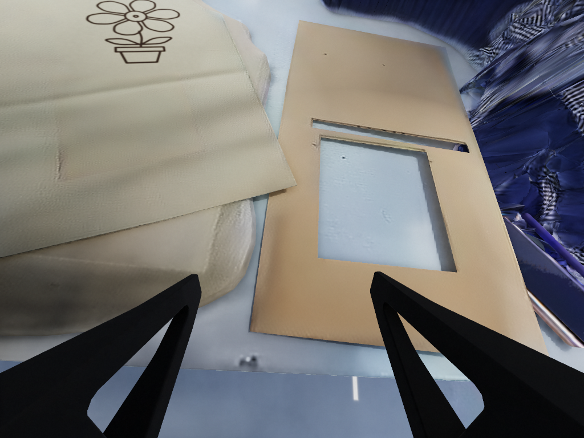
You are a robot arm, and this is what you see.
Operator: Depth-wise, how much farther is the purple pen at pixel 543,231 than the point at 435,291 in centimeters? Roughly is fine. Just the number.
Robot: 6
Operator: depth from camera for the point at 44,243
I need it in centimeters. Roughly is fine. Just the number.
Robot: 20
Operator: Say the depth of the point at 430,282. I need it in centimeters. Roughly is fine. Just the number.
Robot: 25
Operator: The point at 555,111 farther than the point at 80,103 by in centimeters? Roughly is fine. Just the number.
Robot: 5
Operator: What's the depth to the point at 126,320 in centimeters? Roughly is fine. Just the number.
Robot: 7
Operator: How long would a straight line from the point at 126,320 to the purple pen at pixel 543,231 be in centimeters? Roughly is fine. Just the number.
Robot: 48
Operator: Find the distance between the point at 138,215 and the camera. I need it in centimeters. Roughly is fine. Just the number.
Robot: 22
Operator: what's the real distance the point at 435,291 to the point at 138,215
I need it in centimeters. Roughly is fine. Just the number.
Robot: 34
